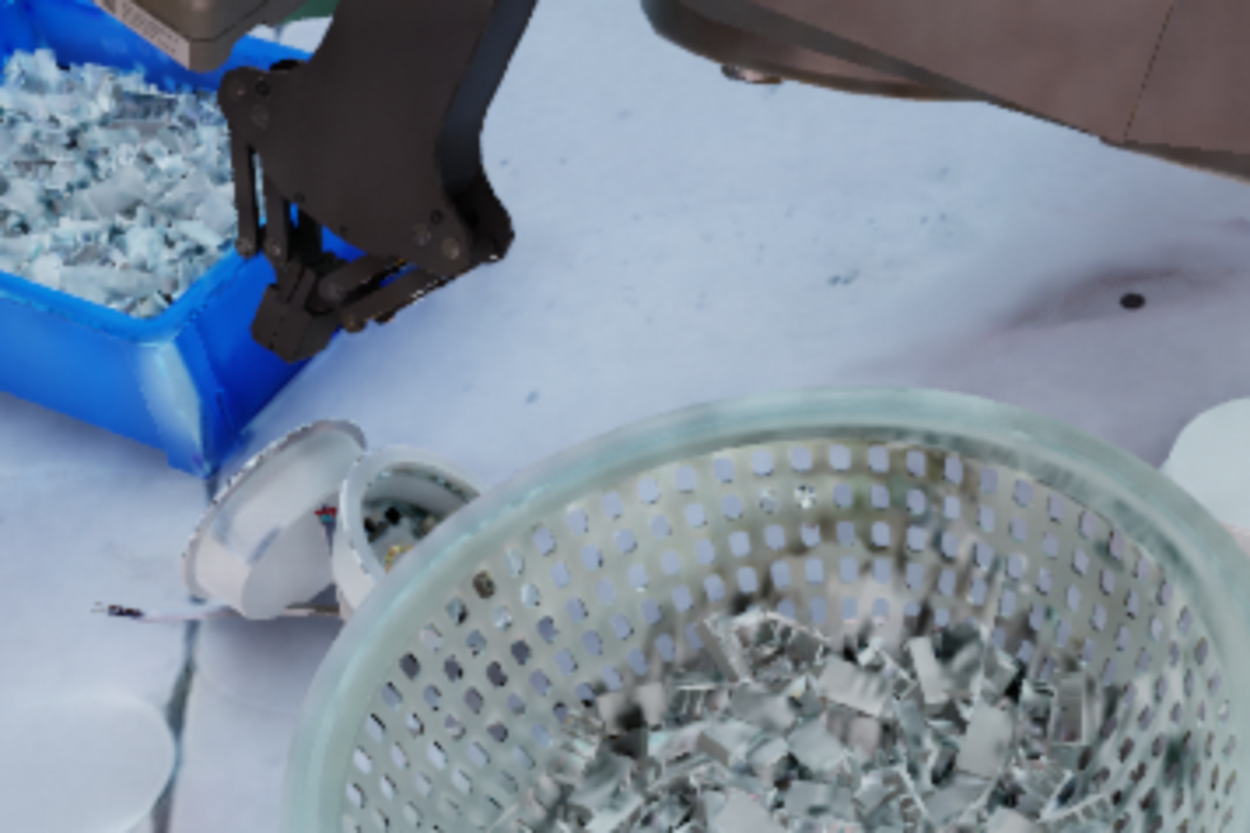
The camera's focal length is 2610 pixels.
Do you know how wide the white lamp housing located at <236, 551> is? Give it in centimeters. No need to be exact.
4 cm

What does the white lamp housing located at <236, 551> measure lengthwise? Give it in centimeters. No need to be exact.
6 cm

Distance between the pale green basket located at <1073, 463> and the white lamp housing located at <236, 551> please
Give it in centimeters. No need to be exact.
26 cm

